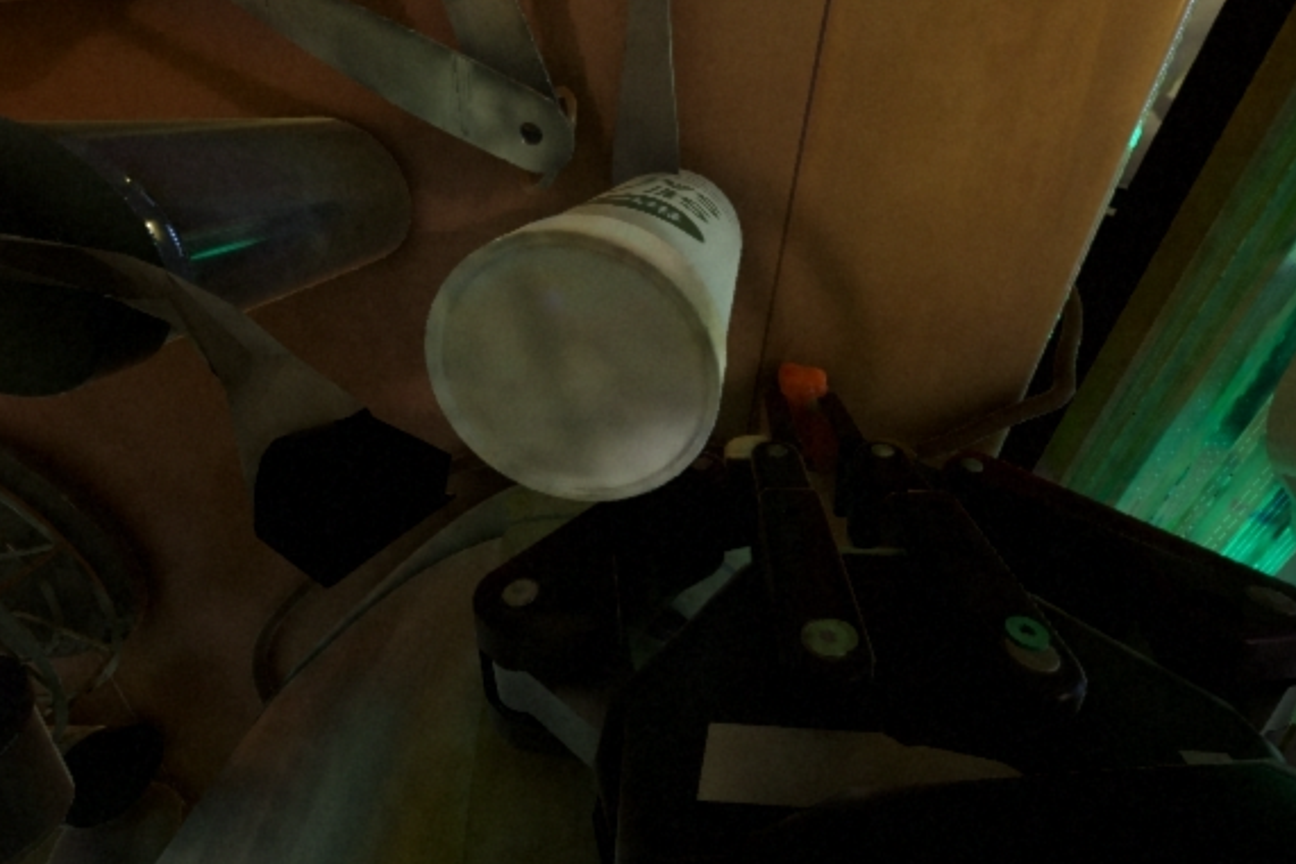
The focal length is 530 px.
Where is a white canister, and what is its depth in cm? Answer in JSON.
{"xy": [638, 354], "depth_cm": 7.1}
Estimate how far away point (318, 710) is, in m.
0.138
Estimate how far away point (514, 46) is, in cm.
11.3
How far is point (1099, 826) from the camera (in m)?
0.030
